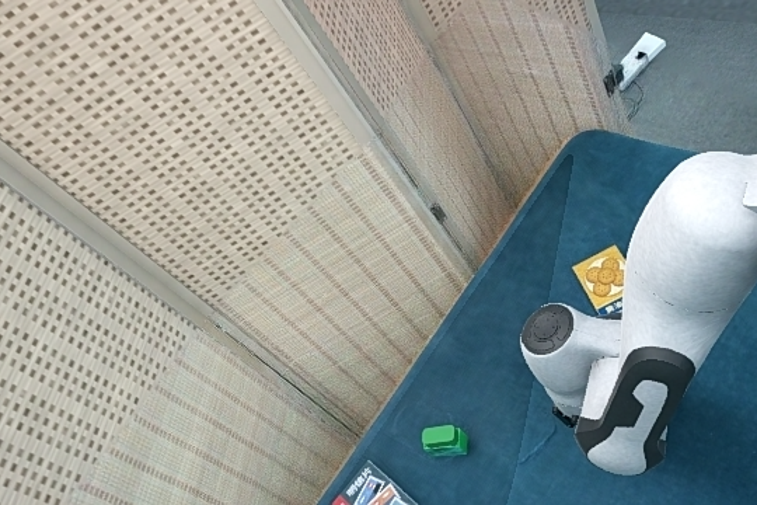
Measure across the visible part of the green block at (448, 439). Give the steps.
Real span ≈ 7.7 cm
Endpoints: (423, 442), (468, 438)
Span in pixels = √((468 - 423)² + (442 - 438)²) = 45 px
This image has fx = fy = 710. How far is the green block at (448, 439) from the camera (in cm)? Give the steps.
Depth = focal length × real span / span in pixels = 710 × 7.7 / 45 = 121.5 cm
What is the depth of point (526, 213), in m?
1.425
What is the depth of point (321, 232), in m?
1.307
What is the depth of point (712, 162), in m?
0.540
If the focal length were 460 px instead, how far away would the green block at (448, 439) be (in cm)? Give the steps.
Depth = focal length × real span / span in pixels = 460 × 7.7 / 45 = 78.7 cm
